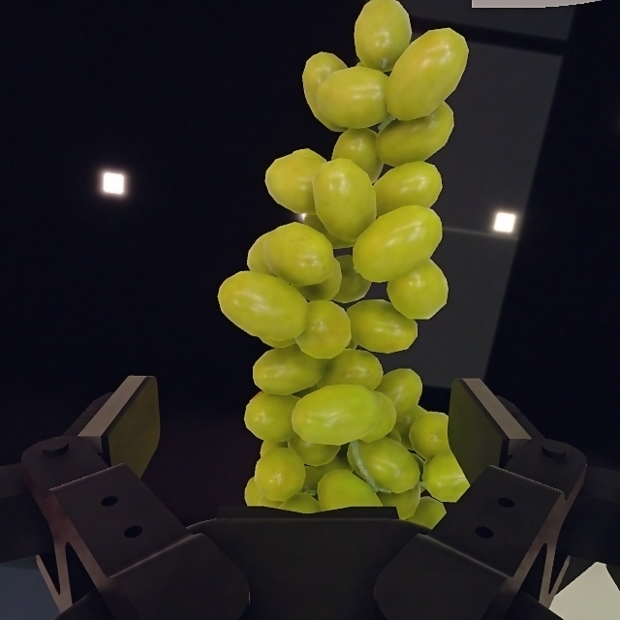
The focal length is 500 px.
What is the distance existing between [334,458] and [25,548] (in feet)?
0.48

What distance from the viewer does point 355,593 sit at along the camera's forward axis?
0.226 ft

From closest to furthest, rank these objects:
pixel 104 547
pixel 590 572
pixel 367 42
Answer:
1. pixel 104 547
2. pixel 367 42
3. pixel 590 572

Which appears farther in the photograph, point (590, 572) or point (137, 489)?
point (590, 572)

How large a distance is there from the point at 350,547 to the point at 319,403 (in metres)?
0.09

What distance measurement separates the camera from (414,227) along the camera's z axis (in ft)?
0.50

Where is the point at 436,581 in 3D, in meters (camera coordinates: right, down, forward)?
(0.015, 0.032, 0.060)

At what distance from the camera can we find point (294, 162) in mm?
179

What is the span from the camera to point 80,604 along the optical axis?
67 millimetres

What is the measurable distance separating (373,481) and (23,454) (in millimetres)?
133

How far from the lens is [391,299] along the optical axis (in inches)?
6.79

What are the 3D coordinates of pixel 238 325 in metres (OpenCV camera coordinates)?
(-0.023, 0.005, 0.160)

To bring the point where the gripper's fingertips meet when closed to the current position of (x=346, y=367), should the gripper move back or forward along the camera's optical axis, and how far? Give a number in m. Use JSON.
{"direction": "forward", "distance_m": 0.046}

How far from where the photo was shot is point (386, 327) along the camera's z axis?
18.6 centimetres

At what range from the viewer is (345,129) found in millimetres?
204

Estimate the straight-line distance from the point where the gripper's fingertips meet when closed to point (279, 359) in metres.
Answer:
0.04

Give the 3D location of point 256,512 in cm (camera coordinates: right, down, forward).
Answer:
(-0.9, 3.5, 8.6)

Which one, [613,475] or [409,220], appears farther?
[409,220]

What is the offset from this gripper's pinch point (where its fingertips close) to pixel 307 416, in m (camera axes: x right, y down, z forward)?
(0.001, 0.009, 0.017)

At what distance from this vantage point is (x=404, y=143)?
17.9 cm

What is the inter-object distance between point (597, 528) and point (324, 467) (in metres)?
0.14

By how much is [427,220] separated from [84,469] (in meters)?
0.11

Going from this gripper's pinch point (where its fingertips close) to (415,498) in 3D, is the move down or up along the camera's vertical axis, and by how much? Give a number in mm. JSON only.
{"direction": "down", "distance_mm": 53}

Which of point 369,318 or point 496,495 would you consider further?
point 369,318

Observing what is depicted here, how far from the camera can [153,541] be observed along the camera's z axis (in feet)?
0.23

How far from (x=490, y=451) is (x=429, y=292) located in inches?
2.35

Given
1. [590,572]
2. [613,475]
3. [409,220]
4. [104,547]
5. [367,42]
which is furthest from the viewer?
[590,572]
